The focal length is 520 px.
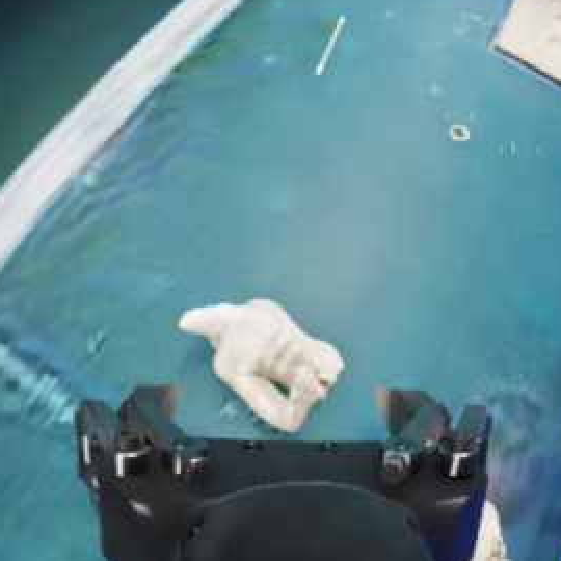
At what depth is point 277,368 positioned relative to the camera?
270 mm

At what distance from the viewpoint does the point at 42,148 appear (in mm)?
327

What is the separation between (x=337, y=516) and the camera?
7.7 centimetres

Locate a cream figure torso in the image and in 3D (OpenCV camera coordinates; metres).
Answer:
(275, 337), at (-0.003, 0.028, 0.258)

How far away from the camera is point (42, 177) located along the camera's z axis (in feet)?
1.049

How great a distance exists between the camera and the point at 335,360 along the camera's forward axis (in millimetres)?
265

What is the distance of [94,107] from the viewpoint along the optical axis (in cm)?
34.1

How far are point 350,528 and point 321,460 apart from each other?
0.178 ft

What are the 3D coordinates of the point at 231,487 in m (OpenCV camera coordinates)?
(-0.011, 0.046, 0.110)

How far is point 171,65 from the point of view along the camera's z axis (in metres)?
0.358

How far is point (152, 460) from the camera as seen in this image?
0.120 m

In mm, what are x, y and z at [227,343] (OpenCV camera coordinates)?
(-27, 32, 265)
